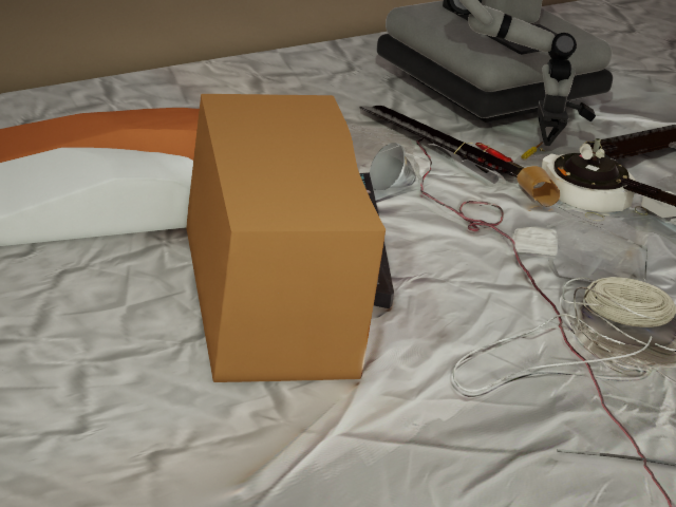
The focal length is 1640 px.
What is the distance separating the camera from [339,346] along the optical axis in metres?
3.228

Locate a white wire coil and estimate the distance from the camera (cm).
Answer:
[636,308], 355.3 cm

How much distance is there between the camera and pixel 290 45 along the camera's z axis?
4.806m

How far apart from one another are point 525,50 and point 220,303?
5.134 ft

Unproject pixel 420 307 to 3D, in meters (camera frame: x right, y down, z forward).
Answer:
(0.180, 0.118, 3.546)

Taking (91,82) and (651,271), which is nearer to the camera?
(651,271)

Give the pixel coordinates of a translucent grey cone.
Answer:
(386, 167)

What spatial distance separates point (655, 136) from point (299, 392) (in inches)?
64.52

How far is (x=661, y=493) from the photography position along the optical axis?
304.7 centimetres

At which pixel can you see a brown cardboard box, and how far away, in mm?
(294,226), 3107 mm

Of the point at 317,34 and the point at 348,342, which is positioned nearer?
the point at 348,342

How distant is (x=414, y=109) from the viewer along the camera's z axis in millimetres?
4489

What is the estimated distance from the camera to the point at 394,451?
3.070 m

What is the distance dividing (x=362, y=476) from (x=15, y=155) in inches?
54.72

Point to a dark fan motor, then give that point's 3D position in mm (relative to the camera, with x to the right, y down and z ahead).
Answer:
(579, 173), at (600, -198, 4065)

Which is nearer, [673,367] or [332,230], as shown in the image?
[332,230]

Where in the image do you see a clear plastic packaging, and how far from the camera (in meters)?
(598, 236), 3.864 meters

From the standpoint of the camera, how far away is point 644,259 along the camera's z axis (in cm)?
386.3

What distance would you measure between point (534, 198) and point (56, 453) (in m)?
1.580

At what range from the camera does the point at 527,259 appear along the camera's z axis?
3793mm

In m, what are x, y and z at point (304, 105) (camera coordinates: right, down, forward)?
(-0.073, -0.328, 3.612)

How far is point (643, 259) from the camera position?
3863mm
